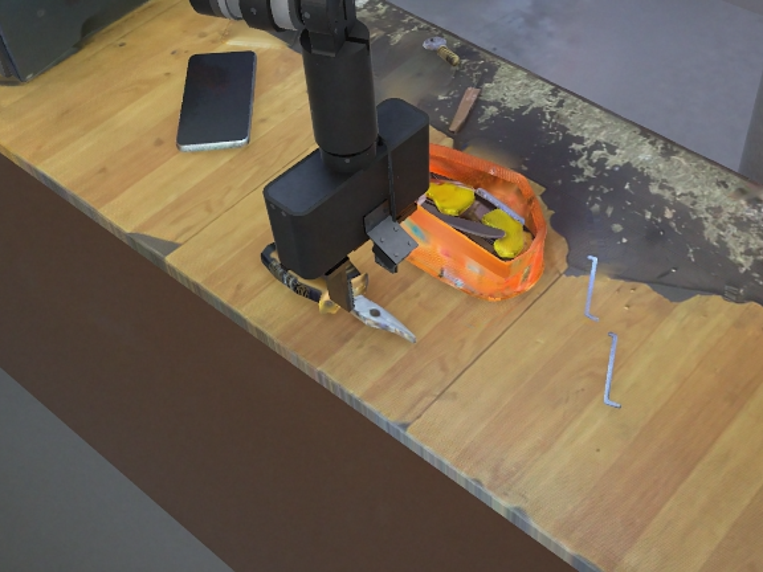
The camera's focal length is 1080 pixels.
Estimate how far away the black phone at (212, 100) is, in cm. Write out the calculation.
Physical span ≈ 7.8 cm
Edge pixels: (182, 98), (252, 104)
Span in pixels = √((252 - 182)² + (104 - 98)²) = 70 px
Depth = focal length × physical span / span in pixels = 1080 × 7.8 / 70 = 120.3 cm
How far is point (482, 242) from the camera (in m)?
1.008
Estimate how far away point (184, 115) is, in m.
1.146
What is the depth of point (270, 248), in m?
1.011
